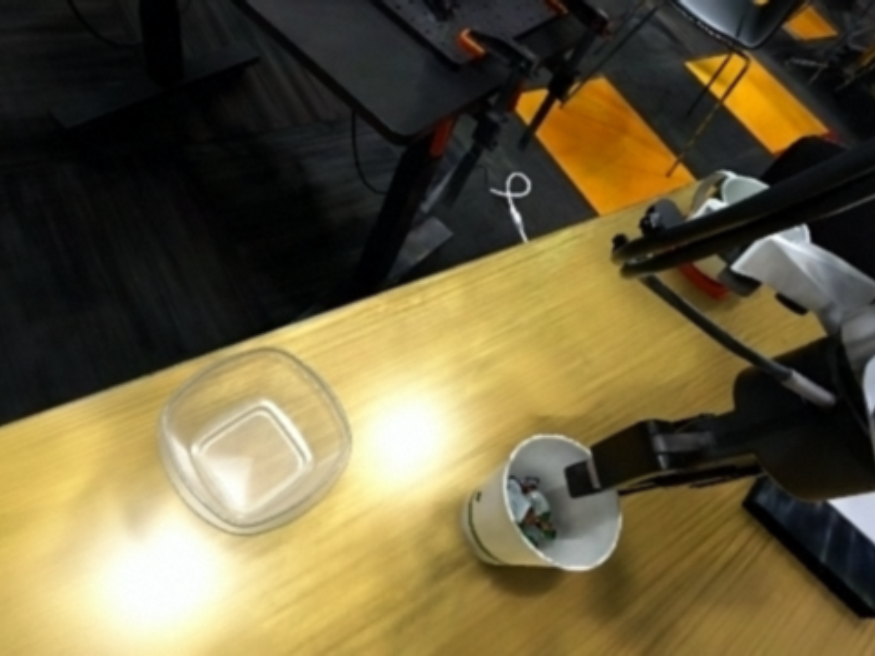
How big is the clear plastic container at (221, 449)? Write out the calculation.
True size ≈ 12.1 cm
Opposite edges: (178, 497), (328, 385)
Size in pixels = √((328 − 178)² + (497 − 385)²) = 187 px
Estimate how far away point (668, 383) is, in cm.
57.7
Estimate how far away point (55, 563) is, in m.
0.349
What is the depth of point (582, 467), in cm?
35.9
